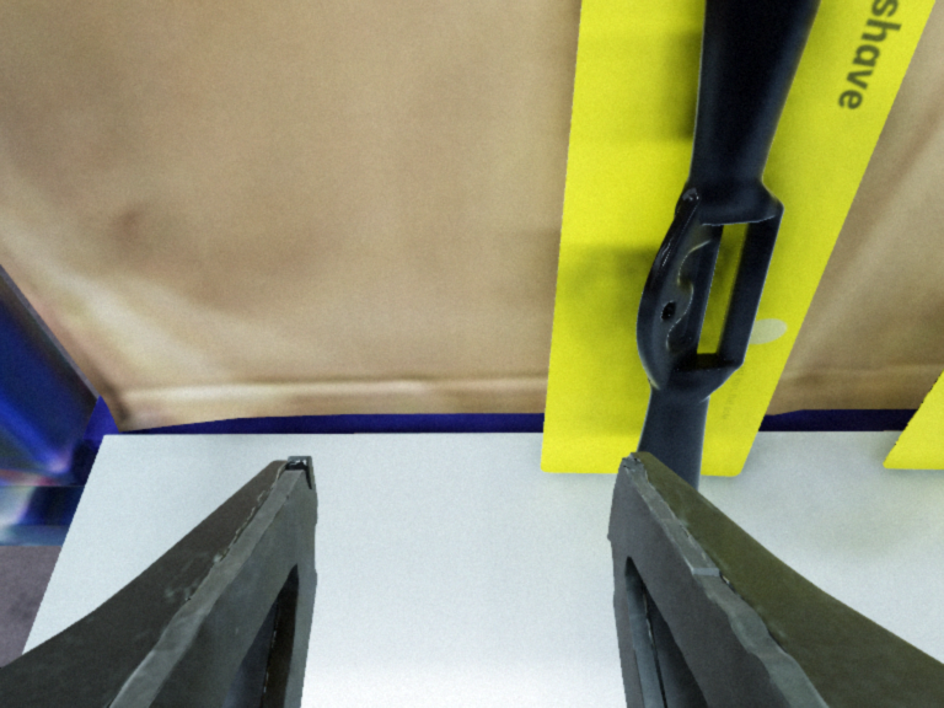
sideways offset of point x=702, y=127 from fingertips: 2.1 inches right
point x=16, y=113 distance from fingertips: 6.6 inches
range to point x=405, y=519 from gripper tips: 6.7 inches
